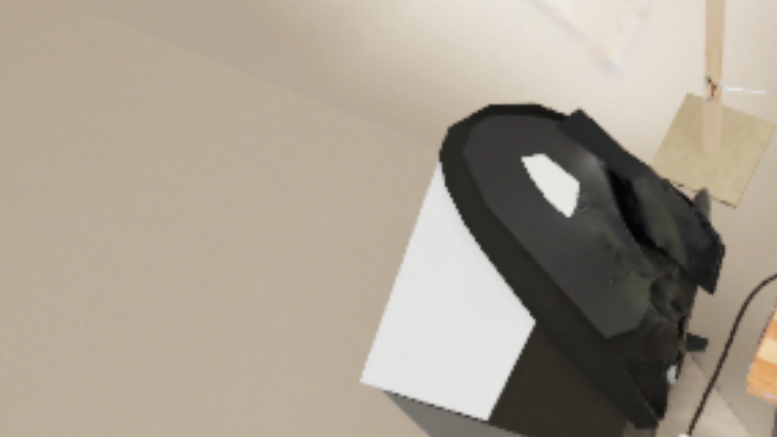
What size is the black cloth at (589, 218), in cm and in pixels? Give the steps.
Actual size ≈ 48.5 cm
Endpoints: (489, 104), (686, 329)
Size in pixels = √((686 - 489)² + (329 - 104)²) = 299 px
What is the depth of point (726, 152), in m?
2.530
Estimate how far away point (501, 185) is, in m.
2.083
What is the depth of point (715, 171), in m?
2.525
